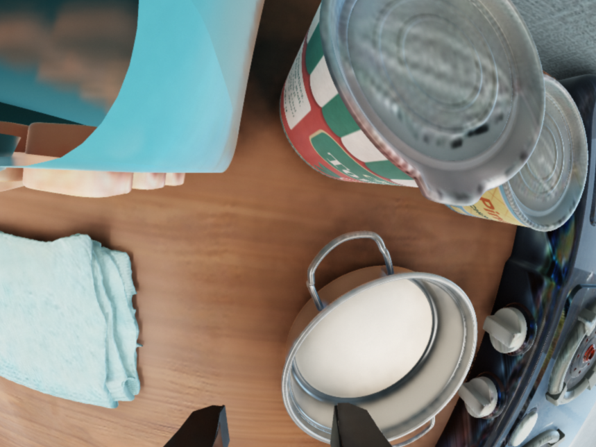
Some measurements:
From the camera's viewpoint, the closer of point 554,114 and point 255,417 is point 554,114.
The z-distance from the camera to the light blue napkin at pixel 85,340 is 5 in.
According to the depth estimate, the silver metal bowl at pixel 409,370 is 7 in from the camera.
